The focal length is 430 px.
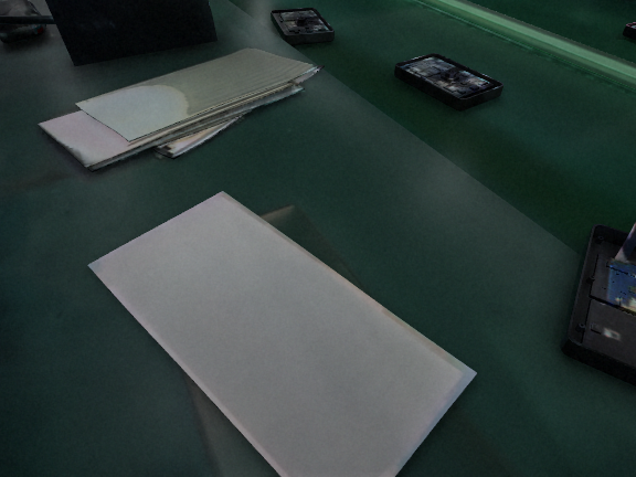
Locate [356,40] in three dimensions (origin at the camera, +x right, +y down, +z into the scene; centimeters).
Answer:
(6.0, -30.8, 66.9)

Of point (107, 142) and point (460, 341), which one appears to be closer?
point (460, 341)

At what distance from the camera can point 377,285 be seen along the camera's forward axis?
298 mm

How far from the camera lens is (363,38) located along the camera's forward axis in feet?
2.217

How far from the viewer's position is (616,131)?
0.468 m

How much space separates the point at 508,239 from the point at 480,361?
0.117 m

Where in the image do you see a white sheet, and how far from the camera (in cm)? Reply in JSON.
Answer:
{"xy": [300, 380], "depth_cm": 24.5}

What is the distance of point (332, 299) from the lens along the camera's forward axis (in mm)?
286

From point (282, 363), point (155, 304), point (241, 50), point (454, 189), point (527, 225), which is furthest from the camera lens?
point (241, 50)

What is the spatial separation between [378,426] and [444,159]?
26.9 cm

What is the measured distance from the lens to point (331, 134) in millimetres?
444

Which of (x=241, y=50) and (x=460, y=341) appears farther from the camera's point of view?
(x=241, y=50)

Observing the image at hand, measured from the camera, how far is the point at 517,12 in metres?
0.769

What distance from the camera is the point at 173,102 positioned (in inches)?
18.82

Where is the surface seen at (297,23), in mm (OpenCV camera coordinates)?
(-31, -335, 673)

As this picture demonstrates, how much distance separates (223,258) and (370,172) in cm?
16.0

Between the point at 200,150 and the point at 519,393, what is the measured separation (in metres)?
0.340

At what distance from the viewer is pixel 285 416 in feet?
0.756
